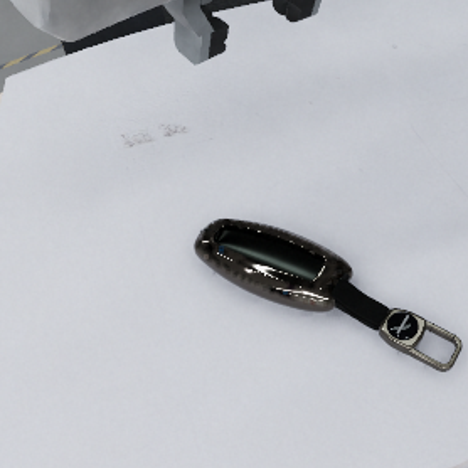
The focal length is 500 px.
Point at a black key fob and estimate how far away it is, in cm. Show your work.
Pixel: (263, 258)
Edge pixels: (200, 233), (460, 341)
Size in pixels = sqrt((460 - 200)**2 + (341 - 233)**2) = 282 px
Actual size ~ 15.1 cm
Distance = focal length * actual size / size in pixels = 500 * 15.1 / 282 = 26.8 cm
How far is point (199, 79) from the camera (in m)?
0.414
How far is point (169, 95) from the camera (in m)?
0.406
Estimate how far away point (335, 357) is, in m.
0.240
